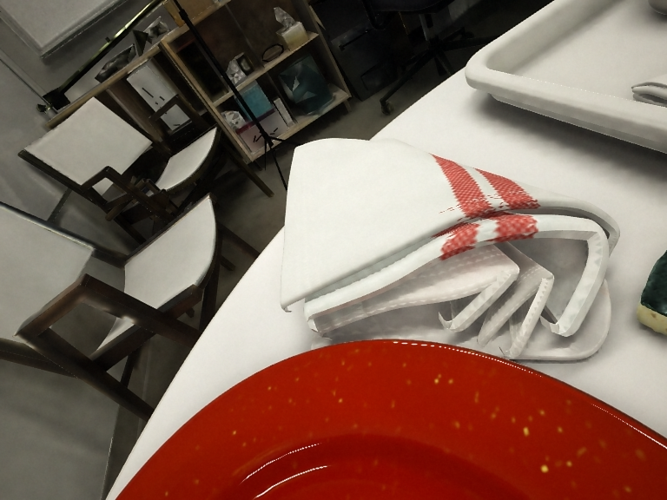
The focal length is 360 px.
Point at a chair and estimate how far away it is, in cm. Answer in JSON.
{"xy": [108, 167], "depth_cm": 128.6}
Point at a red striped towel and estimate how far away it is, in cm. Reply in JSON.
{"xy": [443, 253], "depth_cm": 13.7}
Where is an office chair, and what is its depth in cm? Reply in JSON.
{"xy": [432, 8], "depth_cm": 149.9}
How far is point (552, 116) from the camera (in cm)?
21.7
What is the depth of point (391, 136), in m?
0.300
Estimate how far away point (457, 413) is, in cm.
12.4
